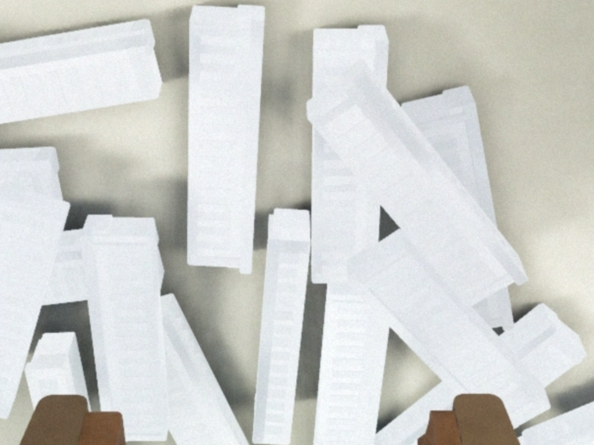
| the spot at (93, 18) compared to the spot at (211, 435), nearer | spot at (93, 18) |
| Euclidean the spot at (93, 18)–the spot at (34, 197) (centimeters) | 2.1 |
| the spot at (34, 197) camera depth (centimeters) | 10.3 |
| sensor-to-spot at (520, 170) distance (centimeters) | 11.0 |
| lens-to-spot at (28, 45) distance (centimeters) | 10.0 |
